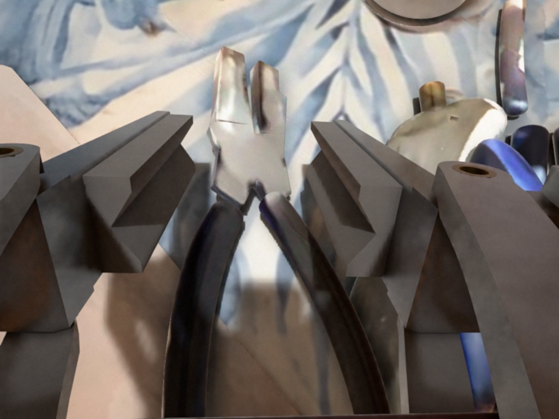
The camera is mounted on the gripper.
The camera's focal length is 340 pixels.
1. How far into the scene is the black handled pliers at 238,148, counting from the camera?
13.4 cm.
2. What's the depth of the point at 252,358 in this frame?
13.2 cm.
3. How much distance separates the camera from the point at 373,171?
6.7 cm.
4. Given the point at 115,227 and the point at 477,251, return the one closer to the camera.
The point at 477,251.
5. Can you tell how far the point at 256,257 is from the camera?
14.2 cm.
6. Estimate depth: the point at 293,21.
16.7 cm.
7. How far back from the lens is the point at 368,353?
11.5 cm.
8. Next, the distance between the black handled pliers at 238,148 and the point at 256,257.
4.5 cm.
